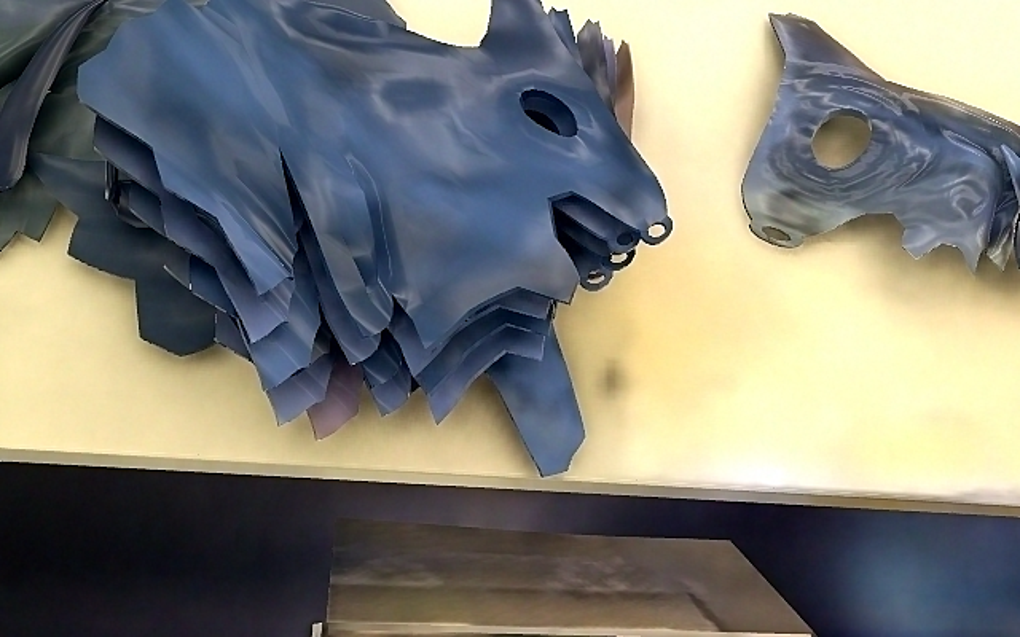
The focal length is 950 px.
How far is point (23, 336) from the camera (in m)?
0.315
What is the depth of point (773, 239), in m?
0.383
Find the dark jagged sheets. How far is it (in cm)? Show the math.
Location: (378, 196)
Edge pixels: (159, 176), (656, 176)
Size in pixels = 656 - 159 = 497 px
Physical size ~ 14.9 cm
Distance from the camera = focal length * physical size / size in pixels = 950 * 14.9 / 497 = 28.5 cm
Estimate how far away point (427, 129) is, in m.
0.312
